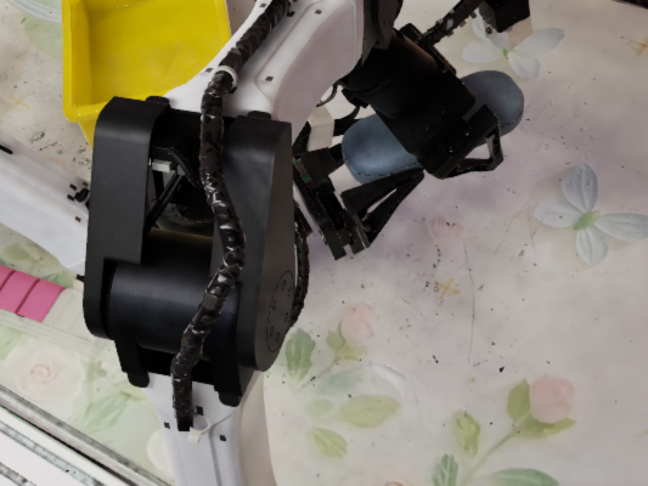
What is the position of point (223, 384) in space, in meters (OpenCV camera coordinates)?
(-0.050, 0.071, 0.485)

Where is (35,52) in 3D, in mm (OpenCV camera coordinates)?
(-336, -222, 1138)

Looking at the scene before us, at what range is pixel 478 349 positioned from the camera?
2.873ft

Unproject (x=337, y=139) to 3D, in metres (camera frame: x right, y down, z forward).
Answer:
(0.014, -0.109, 1.022)

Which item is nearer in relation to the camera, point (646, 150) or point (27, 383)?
point (27, 383)

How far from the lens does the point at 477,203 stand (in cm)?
96.0

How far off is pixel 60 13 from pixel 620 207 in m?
0.690

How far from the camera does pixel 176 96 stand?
47.8cm

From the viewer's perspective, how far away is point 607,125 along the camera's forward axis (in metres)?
0.995

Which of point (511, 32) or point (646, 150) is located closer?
point (511, 32)

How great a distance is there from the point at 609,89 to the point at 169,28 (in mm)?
502

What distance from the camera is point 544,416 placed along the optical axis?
83.6cm

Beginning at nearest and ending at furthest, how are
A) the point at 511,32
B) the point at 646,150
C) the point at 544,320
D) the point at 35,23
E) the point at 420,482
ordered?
the point at 511,32 → the point at 420,482 → the point at 544,320 → the point at 646,150 → the point at 35,23

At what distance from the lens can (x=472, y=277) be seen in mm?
916

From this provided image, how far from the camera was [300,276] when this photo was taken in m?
0.720

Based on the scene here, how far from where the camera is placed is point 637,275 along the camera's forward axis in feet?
2.950

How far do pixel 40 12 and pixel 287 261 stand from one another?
2.656 ft

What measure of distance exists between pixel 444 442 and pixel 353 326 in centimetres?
13.9

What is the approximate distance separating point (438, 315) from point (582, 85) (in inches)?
12.44

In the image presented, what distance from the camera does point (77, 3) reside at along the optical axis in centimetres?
110.2

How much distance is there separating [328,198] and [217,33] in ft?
1.220

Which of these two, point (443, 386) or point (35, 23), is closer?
point (443, 386)

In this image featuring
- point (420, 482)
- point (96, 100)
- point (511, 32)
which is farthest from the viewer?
point (96, 100)
